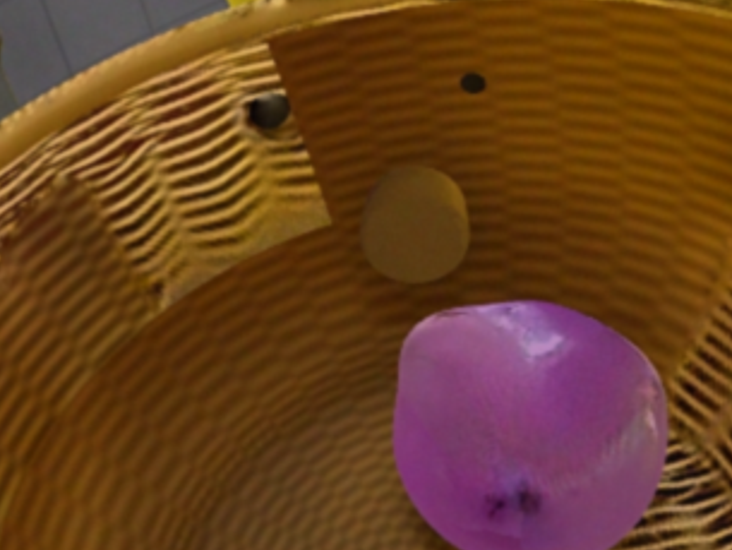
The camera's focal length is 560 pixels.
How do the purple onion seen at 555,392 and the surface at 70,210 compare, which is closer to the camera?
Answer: purple onion seen at 555,392
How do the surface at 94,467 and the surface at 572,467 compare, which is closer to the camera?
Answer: surface at 572,467
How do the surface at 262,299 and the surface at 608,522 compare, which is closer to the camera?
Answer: surface at 608,522
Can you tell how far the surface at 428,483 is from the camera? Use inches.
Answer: 4.7
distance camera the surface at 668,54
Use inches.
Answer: 4.3
